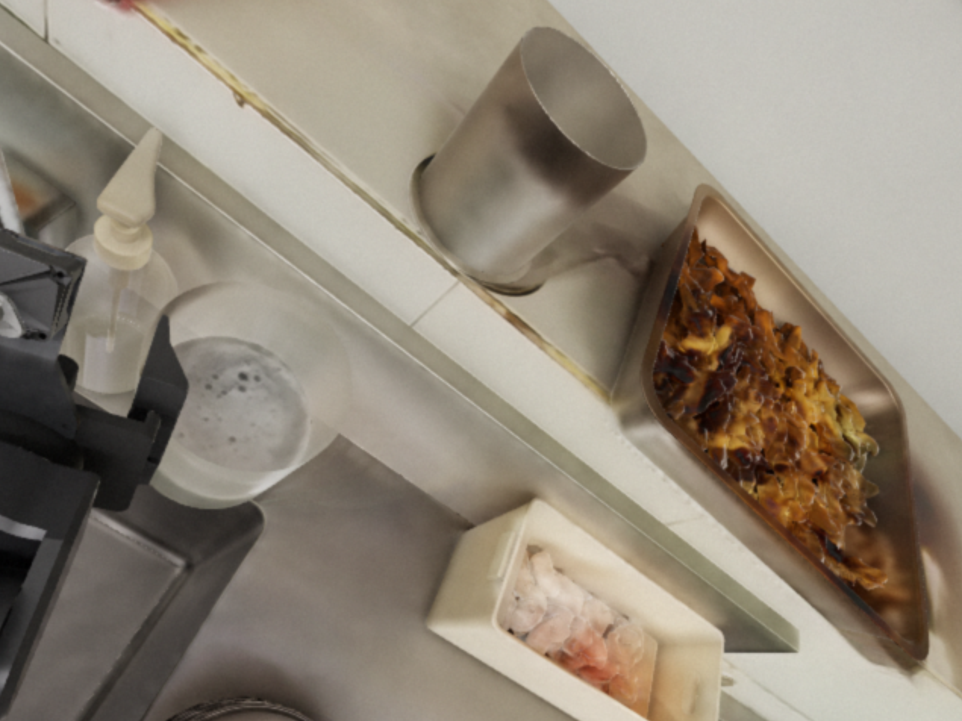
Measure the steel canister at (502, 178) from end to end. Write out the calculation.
Physical size: about 15.5 cm
Endpoints: (433, 248), (610, 71)
Apparent size = sqrt((610 - 433)^2 + (248 - 71)^2) = 250 px
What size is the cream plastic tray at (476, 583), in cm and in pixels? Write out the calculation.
Physical size: about 29.2 cm
Endpoints: (456, 546), (719, 706)
Apparent size = sqrt((719 - 456)^2 + (706 - 546)^2) = 308 px
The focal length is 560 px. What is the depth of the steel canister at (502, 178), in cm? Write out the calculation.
Depth = focal length * physical size / apparent size = 560 * 15.5 / 250 = 34.7 cm
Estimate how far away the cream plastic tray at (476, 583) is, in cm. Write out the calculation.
Depth = focal length * physical size / apparent size = 560 * 29.2 / 308 = 53.1 cm
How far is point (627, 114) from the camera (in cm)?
35.3
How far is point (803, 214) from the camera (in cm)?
67.1
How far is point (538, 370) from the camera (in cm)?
42.3
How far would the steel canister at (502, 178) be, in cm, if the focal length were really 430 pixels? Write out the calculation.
Depth = focal length * physical size / apparent size = 430 * 15.5 / 250 = 26.7 cm
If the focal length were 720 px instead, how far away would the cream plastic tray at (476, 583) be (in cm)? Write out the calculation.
Depth = focal length * physical size / apparent size = 720 * 29.2 / 308 = 68.3 cm
